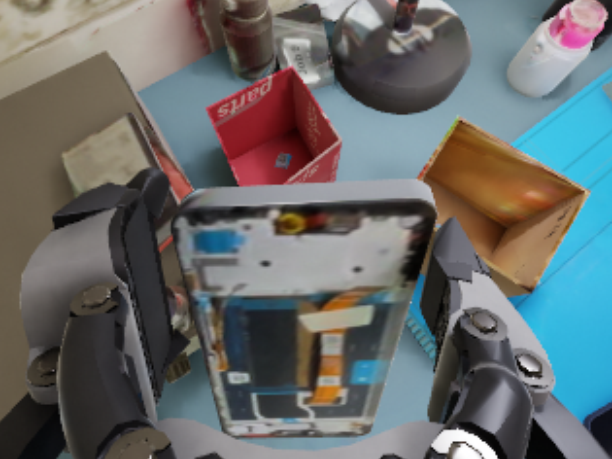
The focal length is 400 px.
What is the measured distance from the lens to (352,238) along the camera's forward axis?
0.402ft

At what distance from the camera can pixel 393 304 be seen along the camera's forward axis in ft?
0.485

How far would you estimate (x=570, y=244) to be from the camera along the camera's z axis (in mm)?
445

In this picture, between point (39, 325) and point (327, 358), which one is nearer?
point (39, 325)

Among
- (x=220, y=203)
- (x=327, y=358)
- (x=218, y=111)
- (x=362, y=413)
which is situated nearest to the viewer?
(x=220, y=203)

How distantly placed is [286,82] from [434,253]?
12.07 inches

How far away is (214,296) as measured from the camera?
0.141 meters

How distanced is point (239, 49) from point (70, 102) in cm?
18.8

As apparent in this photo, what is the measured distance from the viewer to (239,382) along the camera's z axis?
186 mm

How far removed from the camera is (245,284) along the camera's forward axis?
13.7 centimetres

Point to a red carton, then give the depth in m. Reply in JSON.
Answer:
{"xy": [255, 137], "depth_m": 0.439}

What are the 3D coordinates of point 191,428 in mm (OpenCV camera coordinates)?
(-18, 29, 65)

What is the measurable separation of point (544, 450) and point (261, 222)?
79 millimetres

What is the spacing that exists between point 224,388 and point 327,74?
15.24 inches

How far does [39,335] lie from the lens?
84mm

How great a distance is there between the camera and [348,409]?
0.687ft

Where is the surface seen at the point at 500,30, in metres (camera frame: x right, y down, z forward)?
(0.259, -0.269, 0.518)

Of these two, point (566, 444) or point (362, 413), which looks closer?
point (566, 444)
